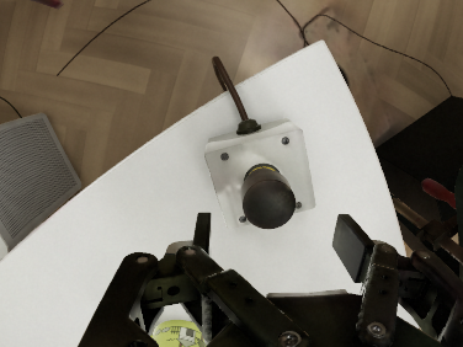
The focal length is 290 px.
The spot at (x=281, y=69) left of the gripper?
Nope
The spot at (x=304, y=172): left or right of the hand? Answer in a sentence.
It's right for the spot at (x=304, y=172).
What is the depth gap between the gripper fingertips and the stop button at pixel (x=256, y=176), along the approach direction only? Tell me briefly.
The stop button at pixel (x=256, y=176): 4 cm.
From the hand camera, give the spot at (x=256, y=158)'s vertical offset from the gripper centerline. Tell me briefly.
Roughly 2 cm up.
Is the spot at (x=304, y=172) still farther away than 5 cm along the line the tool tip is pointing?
Yep
